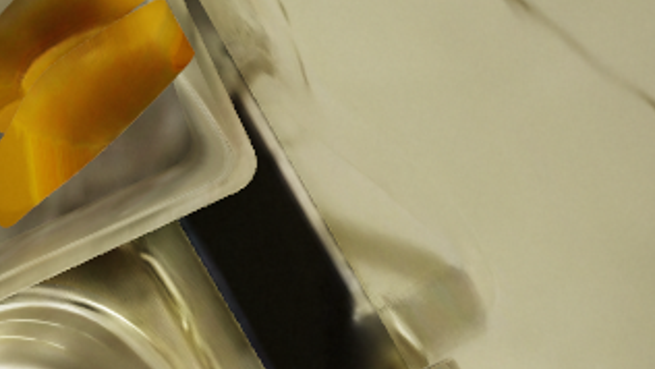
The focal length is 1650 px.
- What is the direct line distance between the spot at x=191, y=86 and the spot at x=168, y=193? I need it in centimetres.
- 7.6 cm.
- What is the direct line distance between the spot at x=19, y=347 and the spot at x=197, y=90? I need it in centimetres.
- 24.5 cm.
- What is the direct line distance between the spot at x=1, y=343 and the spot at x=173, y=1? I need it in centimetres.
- 28.0 cm.
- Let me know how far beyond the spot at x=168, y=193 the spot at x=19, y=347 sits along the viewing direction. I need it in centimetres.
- 15.1 cm.
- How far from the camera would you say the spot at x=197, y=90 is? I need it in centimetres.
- 97.1 cm.
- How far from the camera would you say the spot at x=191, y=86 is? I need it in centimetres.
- 98.5 cm.
